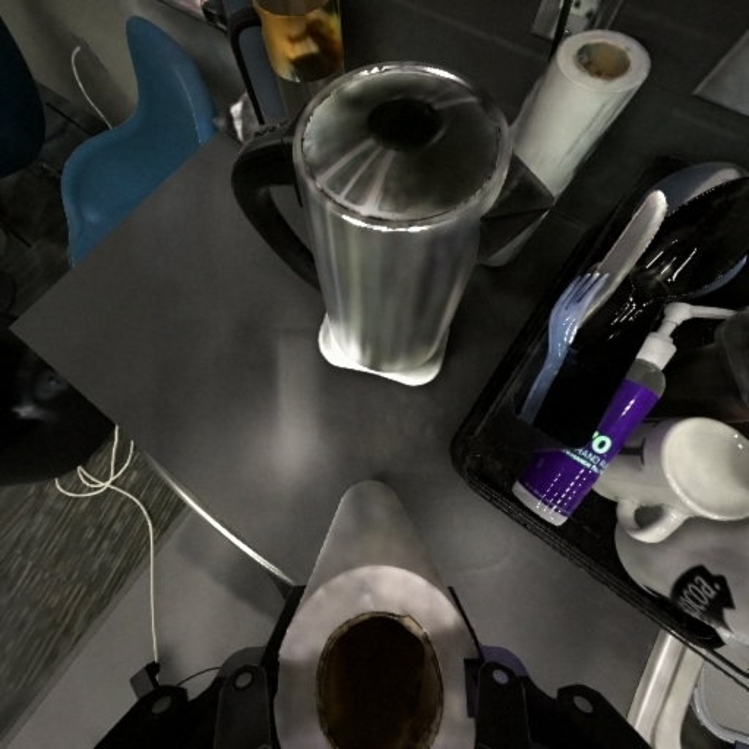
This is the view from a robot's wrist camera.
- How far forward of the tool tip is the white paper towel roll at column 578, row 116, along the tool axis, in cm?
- About 6.0 cm along the axis.
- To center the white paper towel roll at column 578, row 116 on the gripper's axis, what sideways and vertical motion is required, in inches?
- In the tool frame, pointing the fingers straight at the white paper towel roll at column 578, row 116 calls for a shift of 6.3 in right and 12.3 in up.
